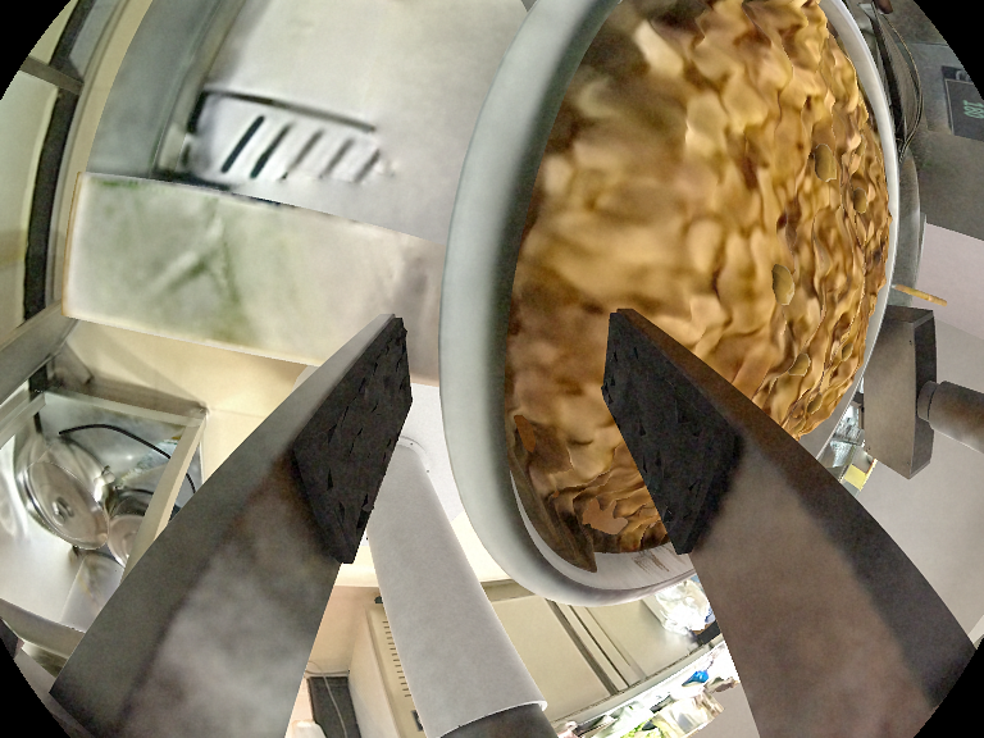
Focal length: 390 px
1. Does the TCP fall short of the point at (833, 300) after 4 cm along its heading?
Yes.
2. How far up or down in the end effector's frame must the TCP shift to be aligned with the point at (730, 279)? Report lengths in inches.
0.7 in up.
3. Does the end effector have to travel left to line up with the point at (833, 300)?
No.
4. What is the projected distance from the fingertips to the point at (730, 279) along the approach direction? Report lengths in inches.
1.2 in.
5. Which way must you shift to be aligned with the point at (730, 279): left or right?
Right.
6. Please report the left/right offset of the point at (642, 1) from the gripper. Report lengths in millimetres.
38 mm to the right.
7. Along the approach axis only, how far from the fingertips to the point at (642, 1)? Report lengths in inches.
0.8 in.
